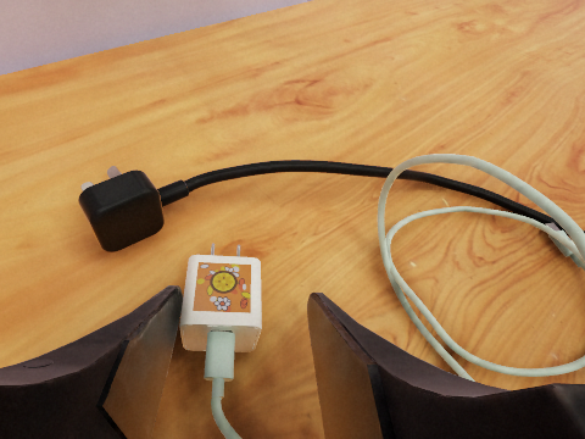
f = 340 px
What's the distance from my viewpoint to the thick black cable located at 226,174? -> Approximately 7.4 inches
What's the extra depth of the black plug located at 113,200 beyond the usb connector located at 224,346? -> Approximately 0.8 inches
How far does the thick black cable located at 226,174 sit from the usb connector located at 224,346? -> Approximately 3.7 inches
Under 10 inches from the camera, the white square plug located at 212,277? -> Yes
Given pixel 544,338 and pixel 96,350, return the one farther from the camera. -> Pixel 544,338
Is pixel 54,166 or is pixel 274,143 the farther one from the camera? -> Pixel 274,143
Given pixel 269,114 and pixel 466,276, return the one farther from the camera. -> Pixel 269,114
